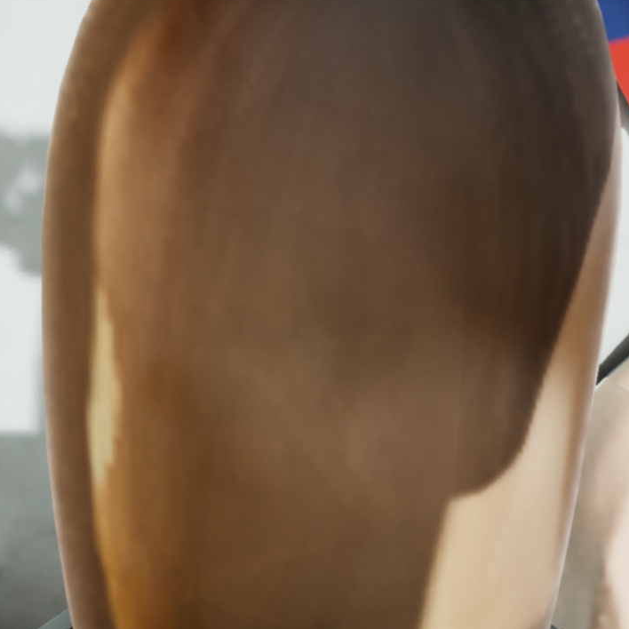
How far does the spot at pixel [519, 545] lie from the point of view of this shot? approx. 59 millimetres
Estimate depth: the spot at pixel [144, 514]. approx. 54 millimetres
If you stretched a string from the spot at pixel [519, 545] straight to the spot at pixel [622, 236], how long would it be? approx. 102 millimetres
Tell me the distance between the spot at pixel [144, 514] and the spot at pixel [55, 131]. approx. 34 millimetres
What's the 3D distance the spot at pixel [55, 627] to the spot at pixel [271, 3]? approx. 80 millimetres
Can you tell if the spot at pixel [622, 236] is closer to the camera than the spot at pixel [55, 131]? no
